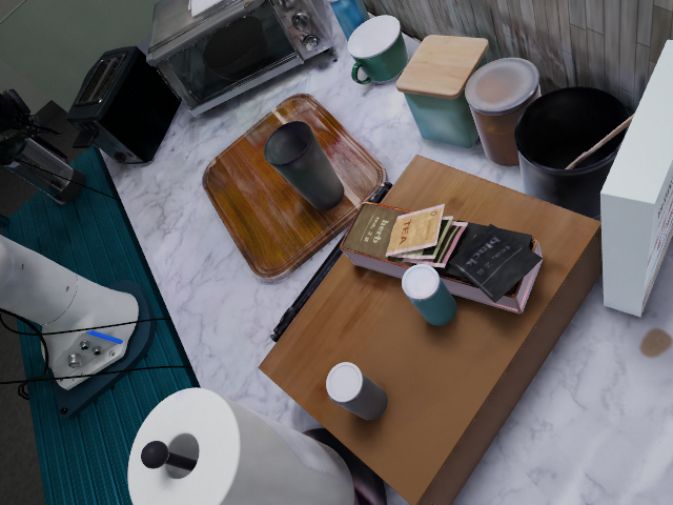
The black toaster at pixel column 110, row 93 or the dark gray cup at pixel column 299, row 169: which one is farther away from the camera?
black toaster
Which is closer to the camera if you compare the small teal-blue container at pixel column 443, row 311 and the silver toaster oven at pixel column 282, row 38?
small teal-blue container
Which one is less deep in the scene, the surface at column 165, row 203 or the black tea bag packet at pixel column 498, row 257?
black tea bag packet at pixel column 498, row 257
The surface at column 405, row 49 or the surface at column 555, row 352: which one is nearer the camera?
surface at column 555, row 352
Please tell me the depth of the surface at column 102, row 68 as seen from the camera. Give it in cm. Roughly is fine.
129
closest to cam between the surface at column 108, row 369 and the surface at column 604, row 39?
surface at column 604, row 39
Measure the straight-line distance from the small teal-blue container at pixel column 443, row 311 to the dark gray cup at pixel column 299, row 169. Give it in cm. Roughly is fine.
37
